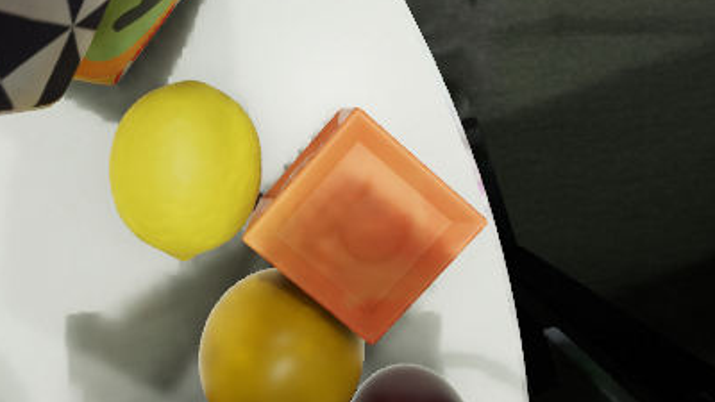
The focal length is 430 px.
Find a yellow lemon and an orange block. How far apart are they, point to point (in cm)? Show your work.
Yellow lemon: pixel (215, 154), depth ≈ 13.1 cm
Orange block: pixel (319, 218), depth ≈ 13.3 cm
Gap in the image plane ≈ 3.7 cm
Depth gap = 13.3 − 13.1 = 0.2 cm
Straight-line distance = √(gap in the image plane² + depth gap²) = √(3.7² + 0.2²) = 3.7 cm
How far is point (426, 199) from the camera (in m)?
0.132
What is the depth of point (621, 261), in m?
0.955
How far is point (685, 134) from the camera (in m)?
0.920
